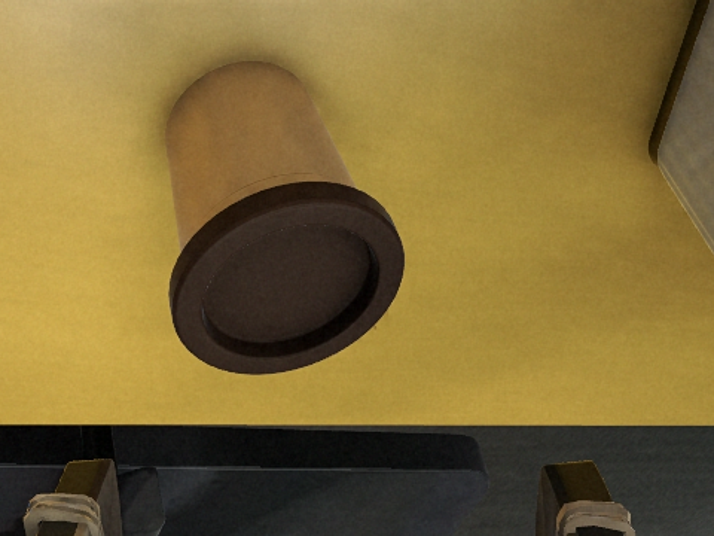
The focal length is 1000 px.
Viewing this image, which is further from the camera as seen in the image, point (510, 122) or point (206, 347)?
point (510, 122)

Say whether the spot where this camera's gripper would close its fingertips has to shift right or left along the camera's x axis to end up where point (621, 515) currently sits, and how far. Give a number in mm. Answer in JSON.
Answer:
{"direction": "right", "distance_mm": 39}

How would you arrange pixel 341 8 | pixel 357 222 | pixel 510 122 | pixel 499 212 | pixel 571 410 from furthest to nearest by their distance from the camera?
1. pixel 571 410
2. pixel 499 212
3. pixel 510 122
4. pixel 341 8
5. pixel 357 222

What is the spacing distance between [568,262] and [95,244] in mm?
142

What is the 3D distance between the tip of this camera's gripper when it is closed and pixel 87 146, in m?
0.108

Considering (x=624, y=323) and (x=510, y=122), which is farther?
(x=624, y=323)

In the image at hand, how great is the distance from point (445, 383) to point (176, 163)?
0.152 metres

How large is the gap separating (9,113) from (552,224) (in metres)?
0.154

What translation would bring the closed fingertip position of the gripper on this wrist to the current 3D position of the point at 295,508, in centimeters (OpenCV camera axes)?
(-2.1, 6.4, 25.1)

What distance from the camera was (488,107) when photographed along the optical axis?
253 mm

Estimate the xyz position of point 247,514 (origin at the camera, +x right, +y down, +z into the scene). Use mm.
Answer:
(-44, 99, 403)

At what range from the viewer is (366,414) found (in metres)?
0.334

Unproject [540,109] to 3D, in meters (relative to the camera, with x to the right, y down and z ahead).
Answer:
(0.047, -0.041, 0.258)

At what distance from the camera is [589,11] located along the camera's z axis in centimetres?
24.0

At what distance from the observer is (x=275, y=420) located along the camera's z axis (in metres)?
0.322

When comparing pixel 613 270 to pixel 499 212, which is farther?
pixel 613 270

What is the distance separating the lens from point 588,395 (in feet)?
1.198

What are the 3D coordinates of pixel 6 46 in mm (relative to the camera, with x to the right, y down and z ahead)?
(-72, -45, 203)

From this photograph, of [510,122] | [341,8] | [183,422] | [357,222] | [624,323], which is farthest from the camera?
[624,323]

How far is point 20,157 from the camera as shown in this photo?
0.730 feet

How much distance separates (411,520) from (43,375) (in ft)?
0.716

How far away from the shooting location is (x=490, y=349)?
0.327 m

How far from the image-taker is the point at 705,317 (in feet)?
1.150

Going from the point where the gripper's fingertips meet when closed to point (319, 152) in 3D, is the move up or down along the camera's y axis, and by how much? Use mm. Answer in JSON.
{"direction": "up", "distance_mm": 57}

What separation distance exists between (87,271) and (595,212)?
0.475 ft

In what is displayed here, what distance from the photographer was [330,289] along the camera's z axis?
0.203 metres

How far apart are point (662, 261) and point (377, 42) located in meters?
0.139
